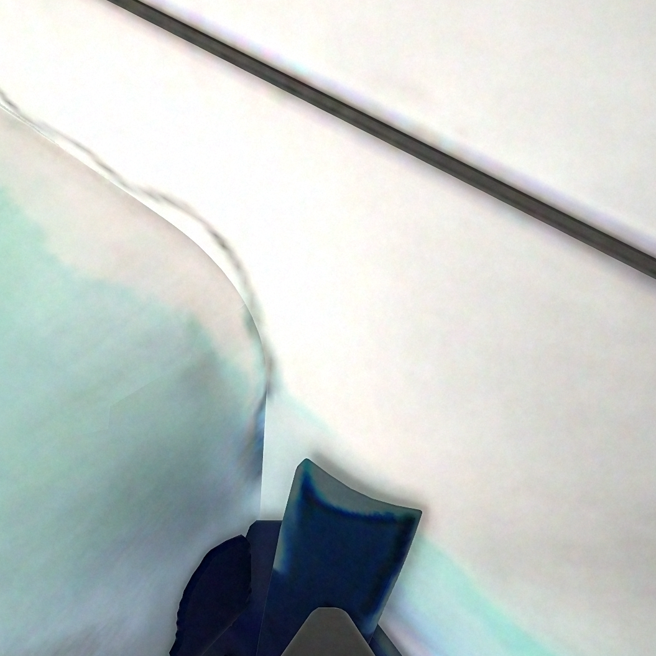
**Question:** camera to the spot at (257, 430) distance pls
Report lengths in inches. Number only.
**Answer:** 5.9

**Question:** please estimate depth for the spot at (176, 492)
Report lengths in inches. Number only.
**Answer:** 5.4

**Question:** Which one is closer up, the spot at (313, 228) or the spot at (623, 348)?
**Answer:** spot at (623, 348)

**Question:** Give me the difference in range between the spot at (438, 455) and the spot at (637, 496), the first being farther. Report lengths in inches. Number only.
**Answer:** 0.8

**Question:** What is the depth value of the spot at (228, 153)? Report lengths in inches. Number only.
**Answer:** 4.6

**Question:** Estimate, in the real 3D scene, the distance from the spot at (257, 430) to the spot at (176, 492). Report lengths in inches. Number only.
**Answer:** 0.8

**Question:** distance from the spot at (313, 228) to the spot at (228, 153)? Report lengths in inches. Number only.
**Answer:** 0.6

